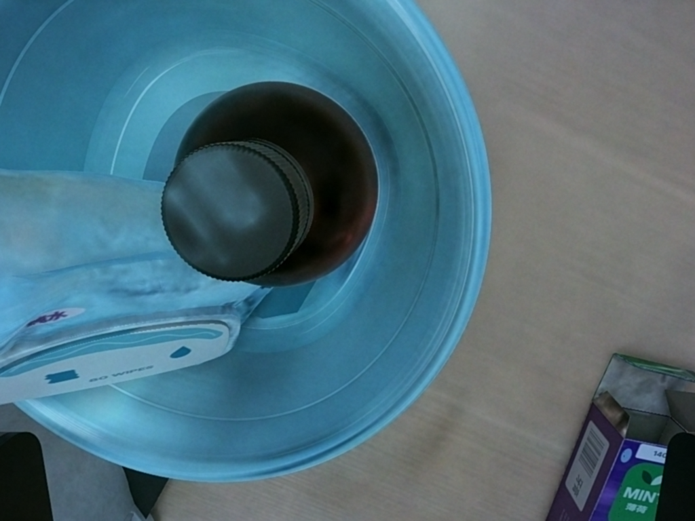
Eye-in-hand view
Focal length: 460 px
Input: Is it the case that point 660,17 lies farther from the camera than point 100,335? Yes or no?
Output: yes
Input: Which one is closer to the lens, point 635,241 or point 365,445, in this image? Answer in a sentence.
Output: Point 635,241 is closer.
Input: What is the depth value of point 5,281? Tell me briefly.
Output: 14.5 cm.
Input: Compare the depth of point 175,214 and point 629,22; which is closer to the camera? Tell me briefly.
Output: Should be point 175,214.
